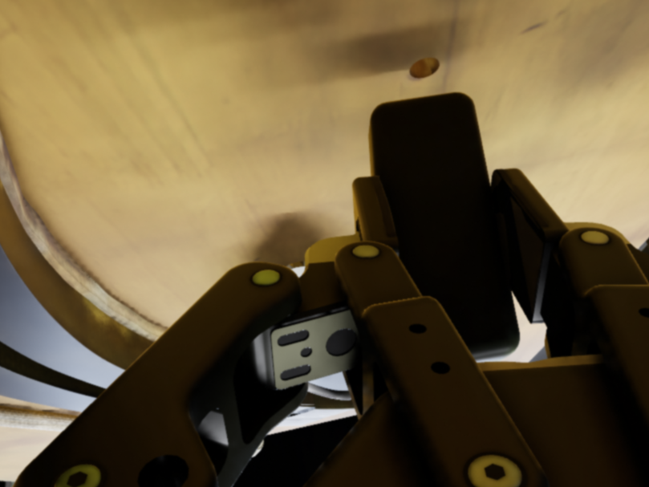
1. Give me the range from the camera to the surface at 28,249.
Options: 209 millimeters | 99 millimeters | 443 millimeters
209 millimeters
2. how much further is the surface at 173,294 than the surface at 484,112 from the cam
Options: 153 millimeters | 96 millimeters
96 millimeters
3. I'd like the distance from the camera to the surface at 232,68.
Options: 571 millimeters | 317 millimeters | 177 millimeters | 1026 millimeters
177 millimeters
4. distance camera the surface at 295,13
Options: 37 millimeters | 17 millimeters | 77 millimeters | 163 millimeters
163 millimeters
5. farther from camera: the surface at 193,453 or the surface at 75,263?
Options: the surface at 193,453 | the surface at 75,263
the surface at 75,263
